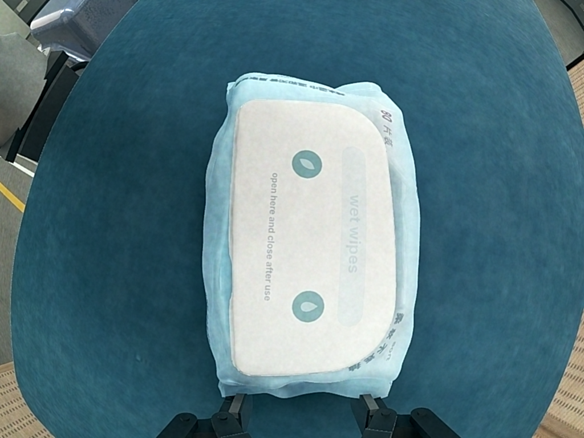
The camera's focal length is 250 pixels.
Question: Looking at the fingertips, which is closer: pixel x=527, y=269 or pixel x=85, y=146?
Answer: Pixel x=527, y=269

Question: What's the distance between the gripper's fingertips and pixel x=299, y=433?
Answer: 56 millimeters

